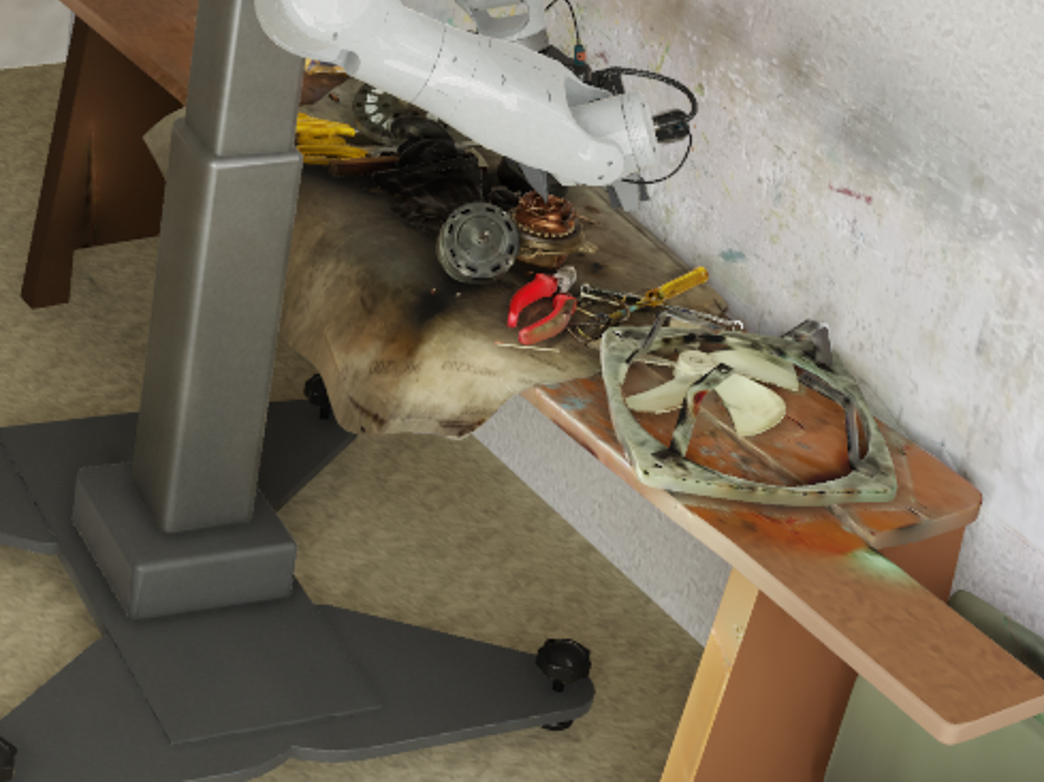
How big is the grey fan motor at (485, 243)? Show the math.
Actual span ≈ 9.6 cm
Endpoints: (435, 243), (518, 243)
Span in pixels = 518 − 435 = 83 px
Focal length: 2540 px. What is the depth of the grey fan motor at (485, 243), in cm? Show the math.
Distance = focal length × actual span ÷ span in pixels = 2540 × 9.6 ÷ 83 = 293.8 cm
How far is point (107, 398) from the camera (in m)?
3.500
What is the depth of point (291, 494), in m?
3.272
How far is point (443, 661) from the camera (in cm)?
299.0
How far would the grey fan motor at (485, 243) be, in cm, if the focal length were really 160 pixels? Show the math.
Distance = focal length × actual span ÷ span in pixels = 160 × 9.6 ÷ 83 = 18.5 cm
